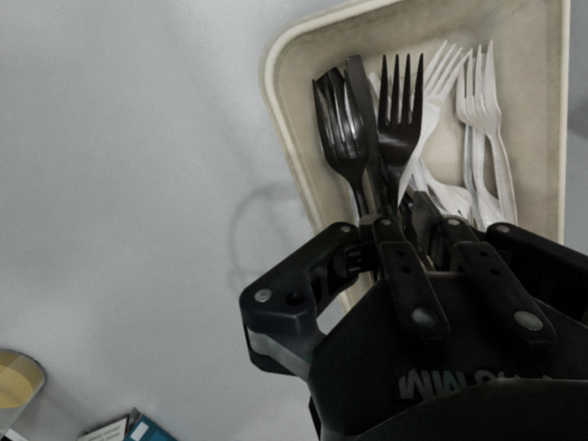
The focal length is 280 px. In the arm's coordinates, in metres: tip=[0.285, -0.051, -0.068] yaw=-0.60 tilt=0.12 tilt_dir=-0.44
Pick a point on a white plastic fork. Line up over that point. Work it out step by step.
White plastic fork: pixel (430, 113)
Spot straight below the gripper: (393, 195)
Gap right in the image ~ 0.029 m
Gap up in the image ~ 0.050 m
Image right, in the arm's axes = (cos(yaw), sin(yaw)) = (cos(-0.60), sin(-0.60)) = (0.825, -0.565)
Image up, in the arm's axes = (-sin(yaw), cos(yaw)) = (0.565, 0.825)
Move = gap right * image right + gap up * image up = 0.029 * (0.825, -0.565) + 0.050 * (0.565, 0.825) = (0.052, 0.025) m
Goal = tip + move = (0.285, -0.051) + (0.052, 0.025) = (0.337, -0.026) m
Distance to move = sqrt(0.052**2 + 0.025**2) = 0.058 m
Lined up before moving (within 0.02 m)? 0.058 >= 0.02, so no
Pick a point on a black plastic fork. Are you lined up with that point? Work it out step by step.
Black plastic fork: pixel (395, 147)
Spot straight below the gripper: (393, 195)
Gap right in the image ~ 0.002 m
Gap up in the image ~ 0.031 m
Image right, in the arm's axes = (cos(yaw), sin(yaw)) = (cos(-0.60), sin(-0.60)) = (0.825, -0.565)
Image up, in the arm's axes = (-sin(yaw), cos(yaw)) = (0.565, 0.825)
Move = gap right * image right + gap up * image up = 0.002 * (0.825, -0.565) + 0.031 * (0.565, 0.825) = (0.019, 0.024) m
Goal = tip + move = (0.285, -0.051) + (0.019, 0.024) = (0.304, -0.027) m
Distance to move = sqrt(0.019**2 + 0.024**2) = 0.031 m
Lined up (within 0.02 m)? 0.031 >= 0.02, so no
